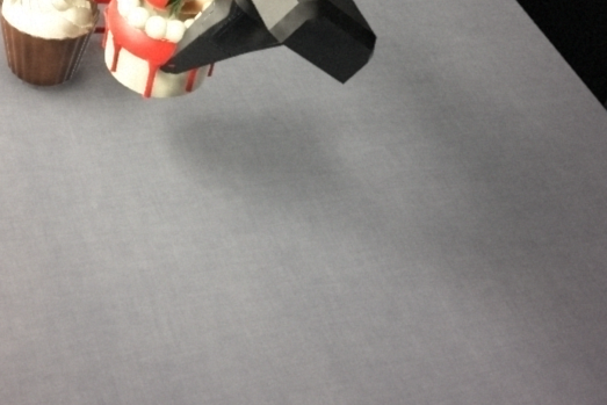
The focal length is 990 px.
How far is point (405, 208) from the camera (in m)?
0.598
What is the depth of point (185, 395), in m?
0.472
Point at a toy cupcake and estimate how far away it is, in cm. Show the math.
Pixel: (43, 34)
Opposite edges: (2, 33), (98, 17)
Apparent size = √((98 - 2)² + (33 - 17)²) = 97 px
Actual size ≈ 5.6 cm
Distance = focal length · actual size / apparent size = 990 · 5.6 / 97 = 57.2 cm
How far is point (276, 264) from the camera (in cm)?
54.3
